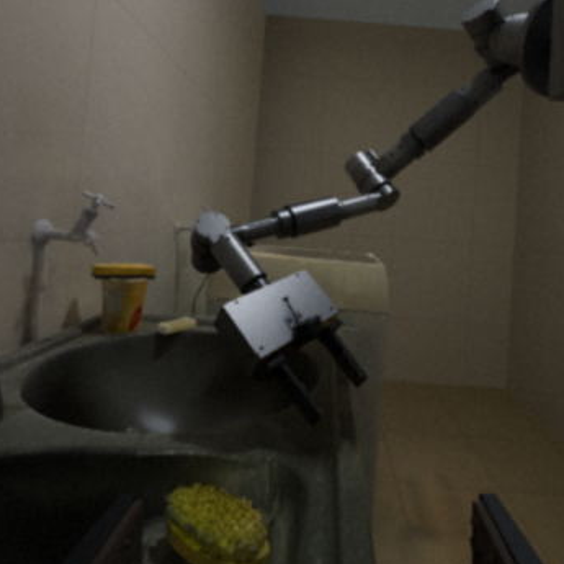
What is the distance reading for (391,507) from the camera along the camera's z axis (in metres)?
1.757

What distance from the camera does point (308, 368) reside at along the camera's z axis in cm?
87.8

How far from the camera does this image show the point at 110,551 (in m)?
0.104

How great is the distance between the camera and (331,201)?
73.3 centimetres

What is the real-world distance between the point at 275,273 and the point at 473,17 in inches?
35.60

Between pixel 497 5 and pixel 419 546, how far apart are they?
1654 millimetres

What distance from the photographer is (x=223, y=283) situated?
1.378 m

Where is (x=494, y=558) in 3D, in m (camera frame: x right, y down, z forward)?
(0.046, 0.056, 0.095)

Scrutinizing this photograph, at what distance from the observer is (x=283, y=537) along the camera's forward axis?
0.454 meters

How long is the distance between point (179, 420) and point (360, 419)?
61.8cm

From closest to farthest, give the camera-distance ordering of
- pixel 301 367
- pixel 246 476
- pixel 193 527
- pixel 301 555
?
1. pixel 301 555
2. pixel 193 527
3. pixel 246 476
4. pixel 301 367

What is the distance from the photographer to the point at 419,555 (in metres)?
1.530

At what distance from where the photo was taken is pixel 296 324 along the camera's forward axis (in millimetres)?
556

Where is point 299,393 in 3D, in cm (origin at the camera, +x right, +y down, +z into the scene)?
(3.0, 12.1, 52.7)

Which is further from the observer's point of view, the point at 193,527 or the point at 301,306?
the point at 301,306

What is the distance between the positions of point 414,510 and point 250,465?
58.69 inches

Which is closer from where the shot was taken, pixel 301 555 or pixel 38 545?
pixel 301 555
